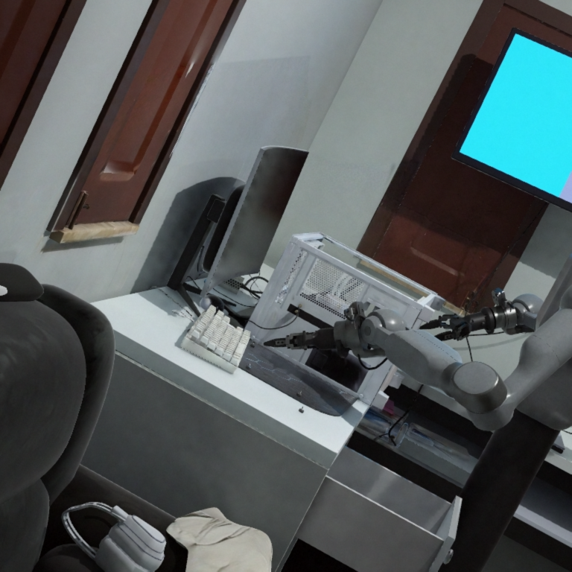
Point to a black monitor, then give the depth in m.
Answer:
(252,200), 2.889 m

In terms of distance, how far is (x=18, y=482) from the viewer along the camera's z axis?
1834mm

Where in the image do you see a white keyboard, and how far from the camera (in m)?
(218,345), 2.544 m

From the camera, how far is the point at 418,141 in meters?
4.005

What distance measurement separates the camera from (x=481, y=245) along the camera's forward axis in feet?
13.129

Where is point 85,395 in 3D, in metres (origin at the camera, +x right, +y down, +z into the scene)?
(-0.334, 0.183, 2.021)

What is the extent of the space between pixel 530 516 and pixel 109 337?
5.860ft

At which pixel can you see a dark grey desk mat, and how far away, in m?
(313, 393), 2.695 m

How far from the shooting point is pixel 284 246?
4.122 meters

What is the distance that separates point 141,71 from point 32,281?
0.434m

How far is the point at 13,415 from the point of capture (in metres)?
1.703

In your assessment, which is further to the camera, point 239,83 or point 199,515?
point 239,83

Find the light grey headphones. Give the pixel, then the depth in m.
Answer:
(129,537), 2.011 m

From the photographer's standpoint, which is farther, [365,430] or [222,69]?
[365,430]

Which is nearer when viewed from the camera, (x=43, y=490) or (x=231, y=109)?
(x=43, y=490)

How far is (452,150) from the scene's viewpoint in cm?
399.5

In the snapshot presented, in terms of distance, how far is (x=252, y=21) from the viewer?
265.1 cm

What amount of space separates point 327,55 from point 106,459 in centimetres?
163.3

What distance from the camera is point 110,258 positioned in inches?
99.47

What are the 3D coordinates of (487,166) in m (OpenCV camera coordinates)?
(0.616, -0.365, 3.709)

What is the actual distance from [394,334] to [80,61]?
103.4 centimetres
